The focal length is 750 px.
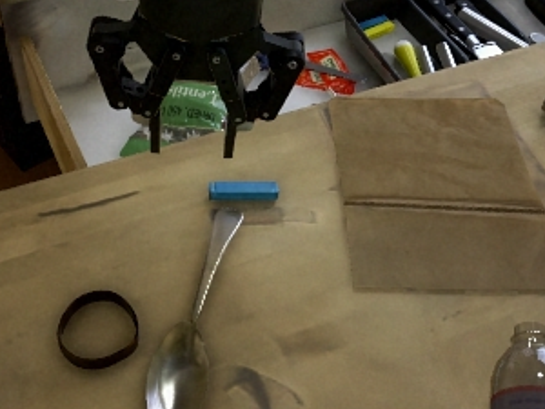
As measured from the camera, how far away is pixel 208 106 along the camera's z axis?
89.8 cm

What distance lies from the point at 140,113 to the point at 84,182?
0.127 m

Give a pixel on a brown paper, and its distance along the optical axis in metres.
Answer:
[406,173], 0.648 metres

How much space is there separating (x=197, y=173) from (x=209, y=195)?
0.108ft

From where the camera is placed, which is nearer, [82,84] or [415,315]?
[415,315]

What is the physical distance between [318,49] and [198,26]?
0.645 m

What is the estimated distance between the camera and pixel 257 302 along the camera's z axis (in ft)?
1.816

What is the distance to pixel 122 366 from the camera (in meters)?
0.509

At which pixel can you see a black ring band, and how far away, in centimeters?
(117, 359), 50.5 centimeters

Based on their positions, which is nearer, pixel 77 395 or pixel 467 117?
pixel 77 395

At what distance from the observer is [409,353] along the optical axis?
53.8 centimetres

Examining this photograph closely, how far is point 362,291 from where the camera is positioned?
0.569m

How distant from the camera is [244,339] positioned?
533 mm

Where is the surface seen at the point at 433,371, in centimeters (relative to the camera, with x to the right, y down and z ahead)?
(11.3, 11.7, 53.0)

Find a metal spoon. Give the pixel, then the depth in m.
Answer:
(177, 388), 0.500 m

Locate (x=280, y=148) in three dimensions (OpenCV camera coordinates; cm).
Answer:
(0.7, -4.9, 65.8)

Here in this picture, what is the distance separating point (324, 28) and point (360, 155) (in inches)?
18.76

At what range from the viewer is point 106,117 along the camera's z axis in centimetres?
93.3

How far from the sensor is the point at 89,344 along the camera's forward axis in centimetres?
51.8

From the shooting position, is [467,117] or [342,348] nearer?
[342,348]
